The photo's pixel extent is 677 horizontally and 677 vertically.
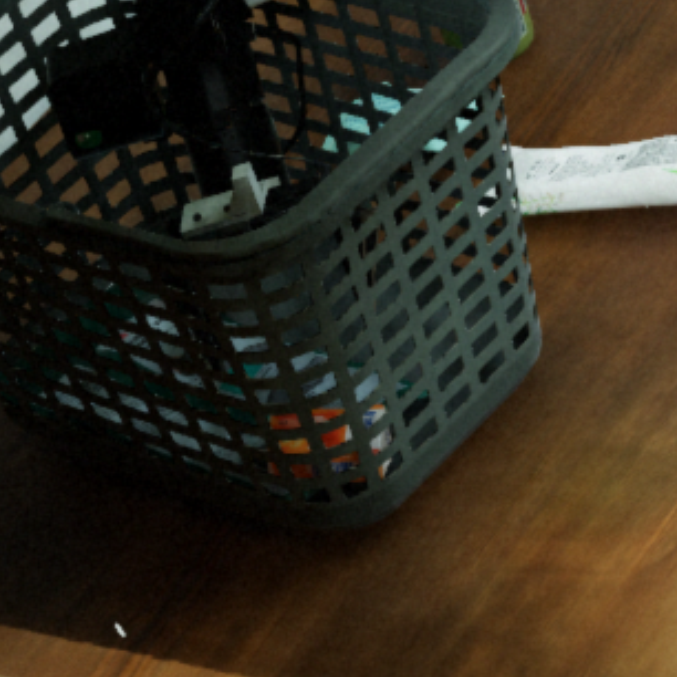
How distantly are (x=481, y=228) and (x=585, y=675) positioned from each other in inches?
11.81

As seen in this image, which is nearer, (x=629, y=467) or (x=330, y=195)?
(x=330, y=195)

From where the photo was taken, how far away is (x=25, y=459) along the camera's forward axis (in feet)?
10.066

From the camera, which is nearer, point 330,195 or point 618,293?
point 330,195

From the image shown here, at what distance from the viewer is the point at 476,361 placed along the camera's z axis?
2896mm

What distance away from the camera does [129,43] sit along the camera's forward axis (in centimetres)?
285.8

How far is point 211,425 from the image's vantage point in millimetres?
2987

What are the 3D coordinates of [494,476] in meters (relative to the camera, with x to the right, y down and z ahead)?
(0.099, 0.088, 2.912)

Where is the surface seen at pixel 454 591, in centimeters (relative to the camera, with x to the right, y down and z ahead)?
(7.2, 15.6, 283.3)

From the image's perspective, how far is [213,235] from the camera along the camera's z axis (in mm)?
2792

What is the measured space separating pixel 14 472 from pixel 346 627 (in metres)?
0.327

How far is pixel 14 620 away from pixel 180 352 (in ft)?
0.744

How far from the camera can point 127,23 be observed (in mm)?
2878

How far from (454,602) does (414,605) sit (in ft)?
0.085

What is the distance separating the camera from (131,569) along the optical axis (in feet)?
9.649

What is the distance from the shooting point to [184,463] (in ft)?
9.601

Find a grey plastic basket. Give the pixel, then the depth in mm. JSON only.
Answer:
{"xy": [478, 366], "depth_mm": 2899}
